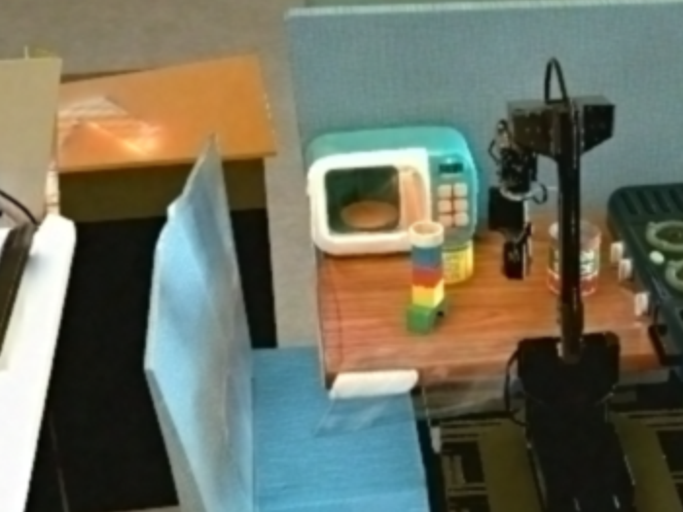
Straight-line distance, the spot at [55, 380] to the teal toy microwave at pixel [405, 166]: 0.86 meters.
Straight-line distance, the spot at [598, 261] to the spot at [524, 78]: 0.29 meters.
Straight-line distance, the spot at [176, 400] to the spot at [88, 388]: 0.90 meters.
